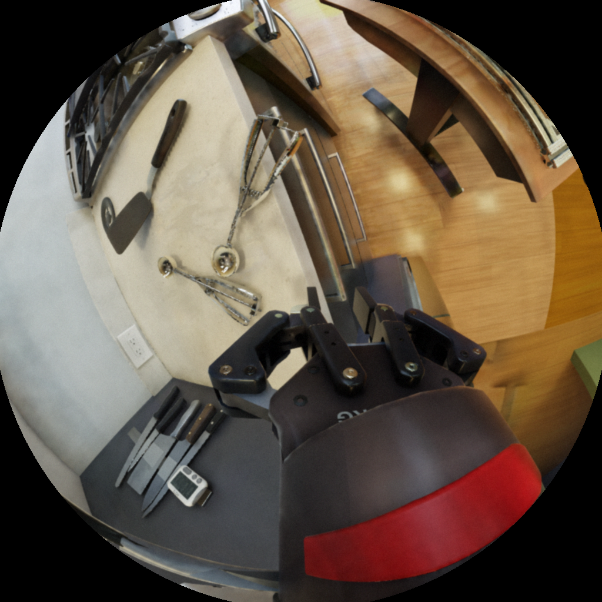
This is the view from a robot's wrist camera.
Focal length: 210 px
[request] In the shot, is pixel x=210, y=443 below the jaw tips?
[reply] Yes
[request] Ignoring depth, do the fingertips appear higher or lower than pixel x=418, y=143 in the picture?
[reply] Lower
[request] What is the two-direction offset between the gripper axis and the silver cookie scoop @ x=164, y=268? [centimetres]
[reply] Left 26.8 centimetres, then down 1.6 centimetres
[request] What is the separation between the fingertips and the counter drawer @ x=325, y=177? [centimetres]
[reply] About 33.5 centimetres
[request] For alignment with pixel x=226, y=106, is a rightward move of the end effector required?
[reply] No
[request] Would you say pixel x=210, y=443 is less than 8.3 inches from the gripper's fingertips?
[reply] No
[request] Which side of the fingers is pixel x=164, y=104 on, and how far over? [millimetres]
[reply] Left 251 millimetres
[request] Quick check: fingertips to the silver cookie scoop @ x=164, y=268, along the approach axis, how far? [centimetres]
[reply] About 17.0 centimetres
